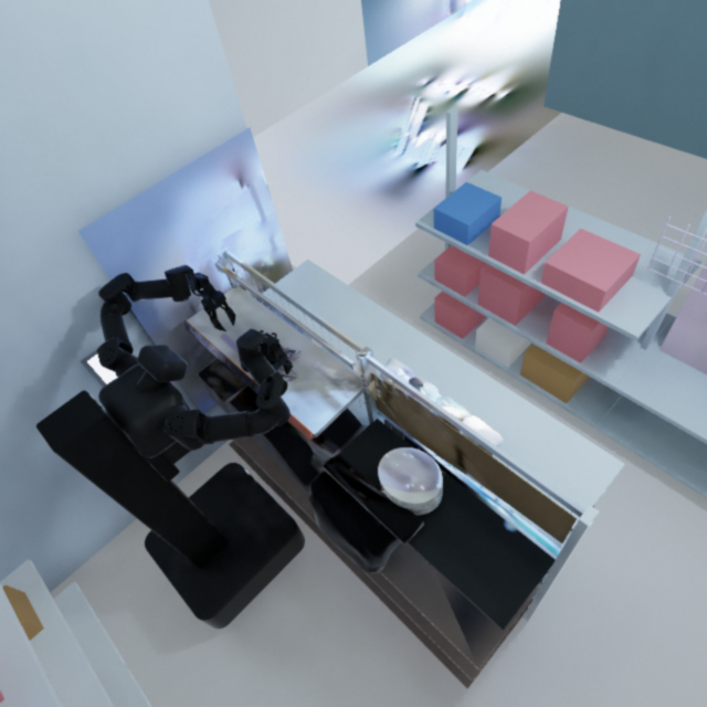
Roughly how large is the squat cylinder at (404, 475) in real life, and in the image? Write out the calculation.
Physical size: about 23.4 cm
Edge pixels: (379, 475), (441, 475)
Size in pixels = 441 - 379 = 62 px
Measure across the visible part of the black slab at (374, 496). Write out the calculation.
Physical size: about 45.1 cm
Edge pixels: (330, 457), (415, 534)
Size in pixels = sqrt((415 - 330)^2 + (534 - 457)^2) = 115 px
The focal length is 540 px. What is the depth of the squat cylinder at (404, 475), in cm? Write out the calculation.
Depth = focal length * physical size / size in pixels = 540 * 23.4 / 62 = 203.8 cm
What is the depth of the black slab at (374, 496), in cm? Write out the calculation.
Depth = focal length * physical size / size in pixels = 540 * 45.1 / 115 = 211.8 cm
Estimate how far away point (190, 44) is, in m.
1.967
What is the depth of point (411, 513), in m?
2.004
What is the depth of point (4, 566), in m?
2.633
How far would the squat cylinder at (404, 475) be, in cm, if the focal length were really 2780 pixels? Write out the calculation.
Depth = focal length * physical size / size in pixels = 2780 * 23.4 / 62 = 1049.2 cm
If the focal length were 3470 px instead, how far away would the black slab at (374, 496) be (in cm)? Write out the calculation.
Depth = focal length * physical size / size in pixels = 3470 * 45.1 / 115 = 1360.8 cm
